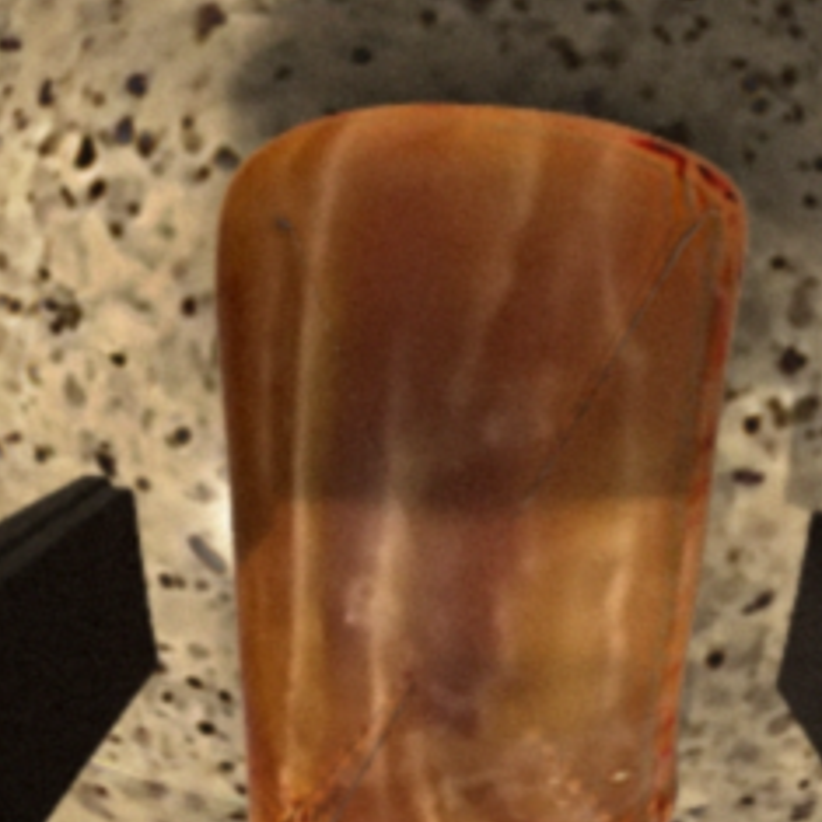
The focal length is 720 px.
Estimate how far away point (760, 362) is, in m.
0.101
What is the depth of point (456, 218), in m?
0.070
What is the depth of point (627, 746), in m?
0.087
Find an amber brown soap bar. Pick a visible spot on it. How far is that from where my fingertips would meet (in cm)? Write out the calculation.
Where the fingertips would meet: pixel (468, 602), depth ≈ 7.4 cm
Amber brown soap bar: pixel (431, 344), depth ≈ 7.2 cm
Ahead = object depth - fingertip depth = 7.2 - 7.4 = -0.2 cm
Right of the fingertips ≈ -0.4 cm
Down from the fingertips ≈ -2.7 cm
Straight-line distance = √(ahead² + right² + down²) = √((-0.2)² + (-0.4)² + (-2.7)²) = 2.7 cm
